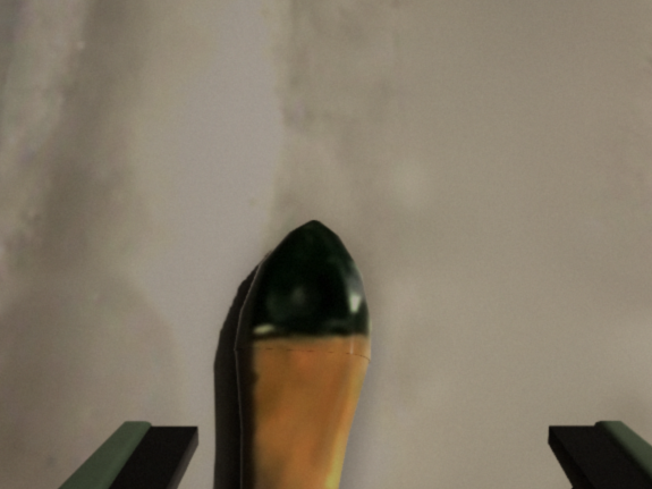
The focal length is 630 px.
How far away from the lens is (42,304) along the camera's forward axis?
0.611ft

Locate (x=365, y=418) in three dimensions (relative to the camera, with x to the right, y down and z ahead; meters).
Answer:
(0.011, 0.049, 0.177)

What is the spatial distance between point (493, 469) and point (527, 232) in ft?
0.242

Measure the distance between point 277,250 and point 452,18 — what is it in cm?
11.3

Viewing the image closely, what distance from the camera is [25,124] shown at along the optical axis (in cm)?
20.8

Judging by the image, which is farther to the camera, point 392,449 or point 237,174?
point 237,174

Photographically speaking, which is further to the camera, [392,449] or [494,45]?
[494,45]

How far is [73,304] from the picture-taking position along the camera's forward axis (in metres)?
0.186

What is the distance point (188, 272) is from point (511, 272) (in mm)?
99

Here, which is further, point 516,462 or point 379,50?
point 379,50

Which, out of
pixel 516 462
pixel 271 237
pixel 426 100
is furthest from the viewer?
pixel 426 100

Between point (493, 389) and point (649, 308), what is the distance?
5.6 centimetres

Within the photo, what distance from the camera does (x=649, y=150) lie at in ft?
0.698

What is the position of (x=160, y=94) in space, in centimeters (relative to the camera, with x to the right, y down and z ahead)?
(-5.5, -5.0, 21.4)

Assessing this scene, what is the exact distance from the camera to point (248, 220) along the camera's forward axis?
198 millimetres

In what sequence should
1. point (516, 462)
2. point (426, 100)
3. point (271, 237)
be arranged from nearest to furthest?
point (516, 462)
point (271, 237)
point (426, 100)

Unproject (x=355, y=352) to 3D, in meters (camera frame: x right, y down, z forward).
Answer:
(0.008, 0.028, 0.166)

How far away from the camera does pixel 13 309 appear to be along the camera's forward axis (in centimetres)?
18.5

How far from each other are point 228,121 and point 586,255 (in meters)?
0.123

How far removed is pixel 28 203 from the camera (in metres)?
0.198

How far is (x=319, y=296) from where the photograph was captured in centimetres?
17.2

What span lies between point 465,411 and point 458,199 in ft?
0.220

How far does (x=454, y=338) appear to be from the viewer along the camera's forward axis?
0.186 metres
